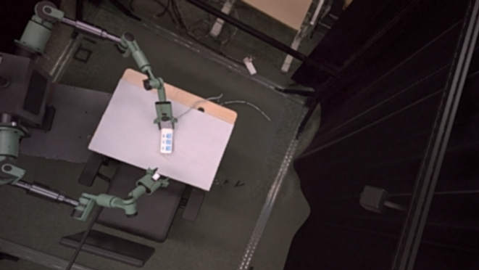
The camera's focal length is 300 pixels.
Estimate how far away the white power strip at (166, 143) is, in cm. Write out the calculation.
True span ≈ 19.4 cm
Edges: (166, 155), (167, 126)
Span in the image = √((167 − 166)² + (155 − 126)²) = 29 px
Depth = focal length × true span / span in the image = 300 × 19.4 / 29 = 200.7 cm
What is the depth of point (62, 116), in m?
2.14
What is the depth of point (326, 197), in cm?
237.0
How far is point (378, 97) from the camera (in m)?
1.94
